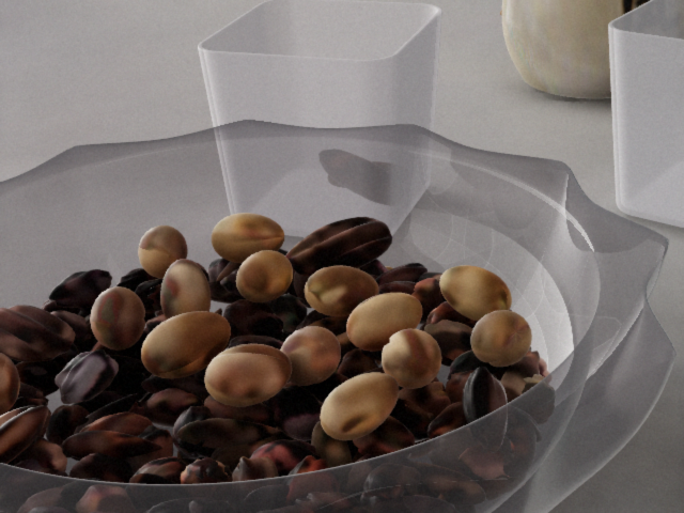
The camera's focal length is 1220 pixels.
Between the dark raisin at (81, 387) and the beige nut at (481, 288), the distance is 9.2 cm.
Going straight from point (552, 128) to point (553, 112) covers 1.8 cm.
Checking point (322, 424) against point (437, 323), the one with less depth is point (322, 424).
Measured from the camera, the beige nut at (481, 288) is 28.1 cm away.
